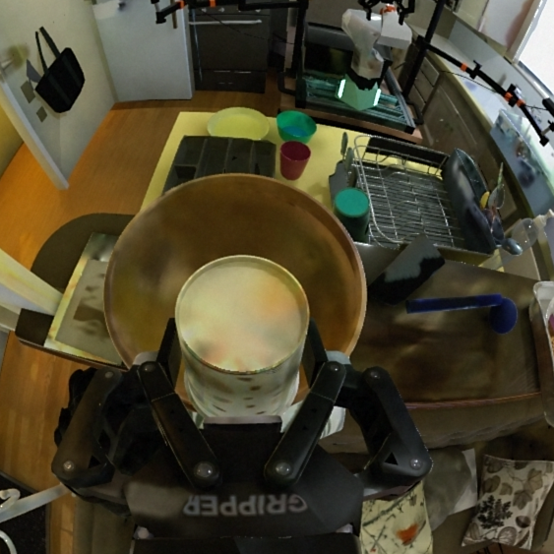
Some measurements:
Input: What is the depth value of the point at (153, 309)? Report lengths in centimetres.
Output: 34.2 cm
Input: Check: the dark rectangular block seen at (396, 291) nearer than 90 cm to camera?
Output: yes
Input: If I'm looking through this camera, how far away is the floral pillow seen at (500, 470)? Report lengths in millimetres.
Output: 779 mm
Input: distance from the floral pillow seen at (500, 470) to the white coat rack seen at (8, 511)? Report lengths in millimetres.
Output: 1646 mm
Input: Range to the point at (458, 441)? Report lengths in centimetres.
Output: 86.0 cm
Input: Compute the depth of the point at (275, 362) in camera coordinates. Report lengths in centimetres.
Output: 11.9 cm
